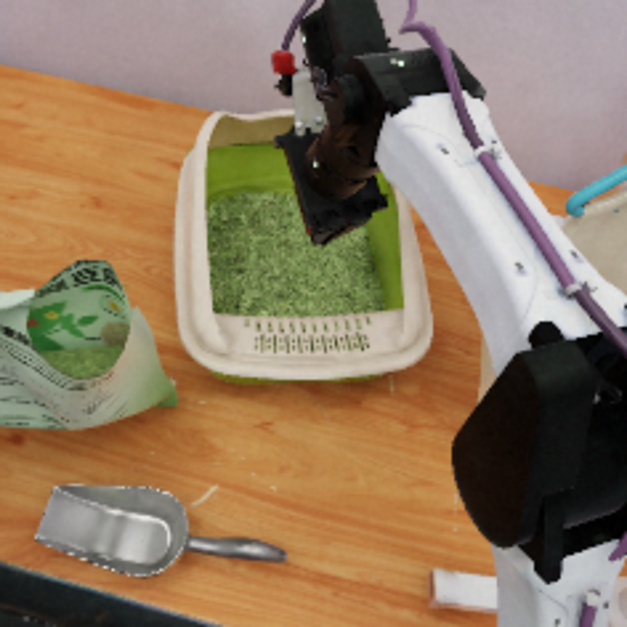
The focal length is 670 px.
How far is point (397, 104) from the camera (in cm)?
40.2
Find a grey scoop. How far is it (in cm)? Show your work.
Pixel: (107, 532)
Edges: (151, 575), (177, 499)
Apparent size = sqrt((177 - 151)^2 + (575 - 499)^2) = 80 px
Actual size: about 7.2 cm
Distance = focal length * actual size / apparent size = 670 * 7.2 / 80 = 60.3 cm
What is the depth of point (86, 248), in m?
0.876
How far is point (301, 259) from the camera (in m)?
0.866
